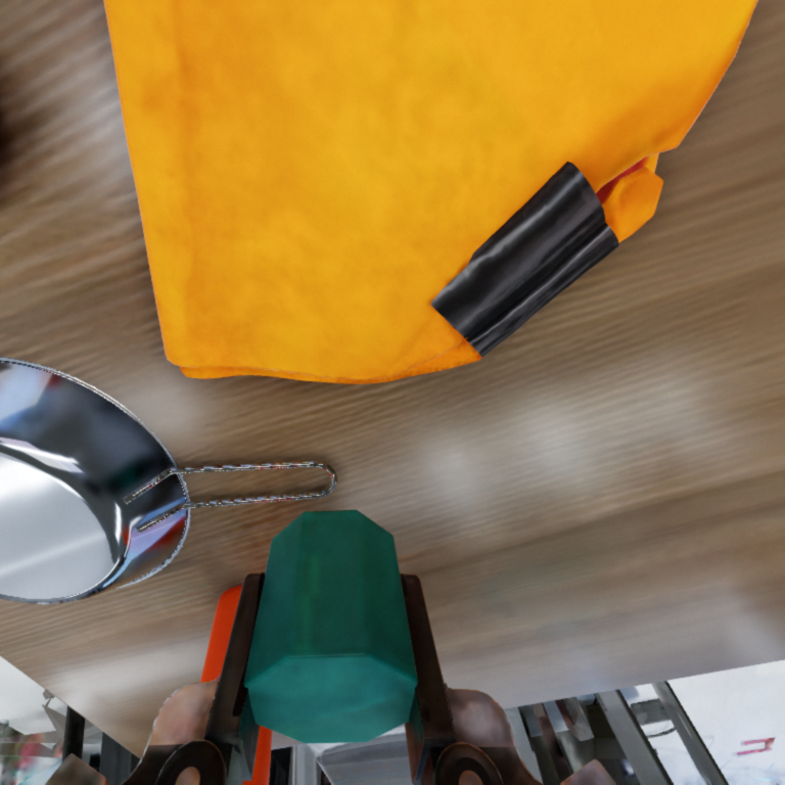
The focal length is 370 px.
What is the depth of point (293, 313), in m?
0.115
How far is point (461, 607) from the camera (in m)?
0.210
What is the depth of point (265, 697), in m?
0.082
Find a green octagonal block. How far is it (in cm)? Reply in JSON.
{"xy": [315, 664], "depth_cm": 7.6}
